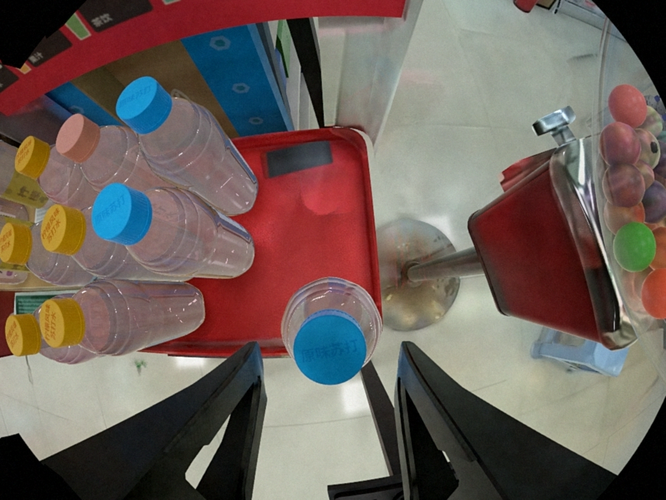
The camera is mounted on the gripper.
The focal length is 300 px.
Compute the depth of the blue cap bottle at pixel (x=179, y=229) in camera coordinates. I'd estimate 6.4 inches.
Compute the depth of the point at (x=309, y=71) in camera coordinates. I'd estimate 11.3 inches.
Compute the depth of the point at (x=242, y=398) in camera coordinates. I'd estimate 3.5 inches.
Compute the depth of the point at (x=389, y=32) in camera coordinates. I'd estimate 6.5 inches.
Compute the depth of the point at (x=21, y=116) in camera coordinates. I'd estimate 6.1 inches.
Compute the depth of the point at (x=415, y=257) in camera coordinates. I'd estimate 38.1 inches.
